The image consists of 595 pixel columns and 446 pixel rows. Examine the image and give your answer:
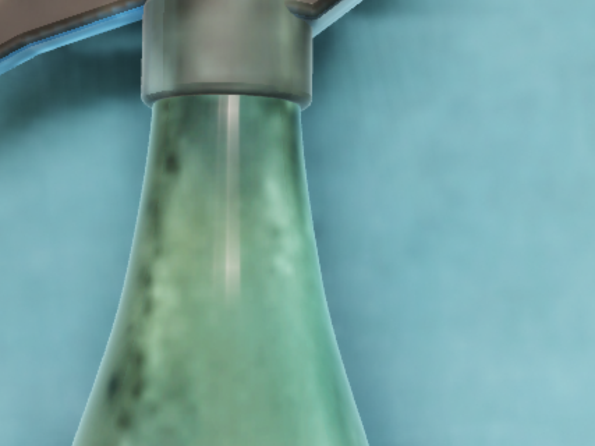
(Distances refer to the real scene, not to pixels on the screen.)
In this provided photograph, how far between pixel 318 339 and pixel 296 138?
0.103ft

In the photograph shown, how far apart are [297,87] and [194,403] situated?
0.050 m

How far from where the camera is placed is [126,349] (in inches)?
4.97

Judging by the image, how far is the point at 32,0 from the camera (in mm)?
134

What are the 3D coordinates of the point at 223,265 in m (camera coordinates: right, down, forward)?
(-0.011, 0.006, 0.124)

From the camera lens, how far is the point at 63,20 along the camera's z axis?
13.4 centimetres

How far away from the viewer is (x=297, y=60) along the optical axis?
0.434ft

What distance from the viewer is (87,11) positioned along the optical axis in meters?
0.134

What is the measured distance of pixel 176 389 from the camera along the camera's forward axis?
120mm

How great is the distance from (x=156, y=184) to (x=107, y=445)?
0.039 metres

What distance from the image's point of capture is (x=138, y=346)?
12.5cm

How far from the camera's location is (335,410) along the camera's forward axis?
0.418 feet

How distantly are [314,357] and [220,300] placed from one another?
0.017m

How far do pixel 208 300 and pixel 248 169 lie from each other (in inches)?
0.81

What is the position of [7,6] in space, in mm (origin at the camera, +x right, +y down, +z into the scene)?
(-47, -35, 134)

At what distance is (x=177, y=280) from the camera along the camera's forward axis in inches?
4.90

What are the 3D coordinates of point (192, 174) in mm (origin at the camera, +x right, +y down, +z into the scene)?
(-16, -7, 127)

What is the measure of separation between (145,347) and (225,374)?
0.51 inches
